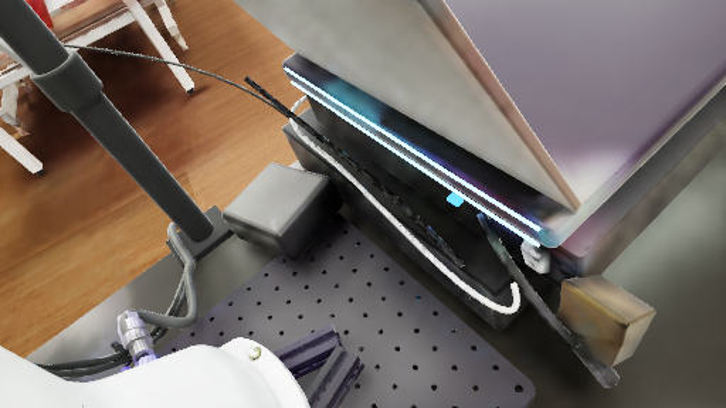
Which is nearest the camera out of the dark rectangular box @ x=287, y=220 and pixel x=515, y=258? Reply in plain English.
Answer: In the depth comparison of the dark rectangular box @ x=287, y=220 and pixel x=515, y=258, the closer one is pixel x=515, y=258.
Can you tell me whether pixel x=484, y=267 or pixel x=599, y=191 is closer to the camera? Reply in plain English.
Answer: Of pixel x=484, y=267 and pixel x=599, y=191, the camera is closer to pixel x=599, y=191.
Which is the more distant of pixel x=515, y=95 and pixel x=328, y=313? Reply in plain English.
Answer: Between pixel x=515, y=95 and pixel x=328, y=313, the greater distance from the camera belongs to pixel x=328, y=313.
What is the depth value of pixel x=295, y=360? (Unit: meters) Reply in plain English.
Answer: Measured from the camera, pixel x=295, y=360 is 0.456 meters away.
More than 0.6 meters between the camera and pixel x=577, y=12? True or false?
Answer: false
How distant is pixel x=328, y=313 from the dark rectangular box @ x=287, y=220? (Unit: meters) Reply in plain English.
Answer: The segment joining the dark rectangular box @ x=287, y=220 and pixel x=328, y=313 has a length of 0.111 meters.
